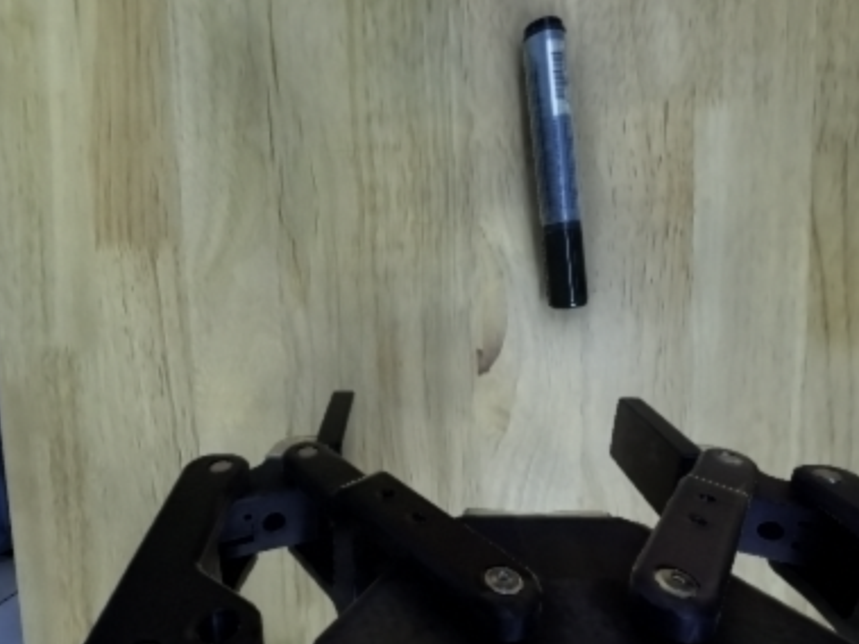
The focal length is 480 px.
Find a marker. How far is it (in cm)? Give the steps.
Position in the image: (547, 75)
Edge pixels: (542, 18), (559, 228)
Size in the image = sqrt((559 - 542)**2 + (228 - 18)**2) = 211 px
Physical size ~ 9.0 cm
Depth = focal length * physical size / size in the image = 480 * 9.0 / 211 = 20.5 cm
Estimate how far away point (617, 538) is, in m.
0.090
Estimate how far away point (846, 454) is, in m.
0.228
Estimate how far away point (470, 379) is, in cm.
24.6
